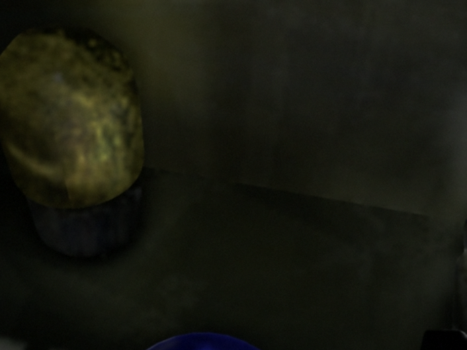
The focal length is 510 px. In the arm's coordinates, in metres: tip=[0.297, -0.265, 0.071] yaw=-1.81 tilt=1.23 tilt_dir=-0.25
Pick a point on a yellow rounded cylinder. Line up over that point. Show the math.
Yellow rounded cylinder: pixel (43, 128)
Spot straight below the gripper: (203, 333)
Gap right in the picture ~ -0.041 m
Gap up in the picture ~ 0.043 m
Picture right, in the arm's axes = (cos(yaw), sin(yaw)) = (cos(-1.81), sin(-1.81)) = (-0.237, -0.972)
Picture up, in the arm's axes = (-sin(yaw), cos(yaw)) = (0.972, -0.237)
Move = gap right * picture right + gap up * picture up = -0.041 * (-0.237, -0.972) + 0.043 * (0.972, -0.237) = (0.052, 0.030) m
Target = tip + move = (0.297, -0.265) + (0.052, 0.030) = (0.349, -0.235) m
Distance to move = sqrt(0.052**2 + 0.030**2) = 0.060 m
Lined up already (within 0.02 m)? 0.060 >= 0.02, so no
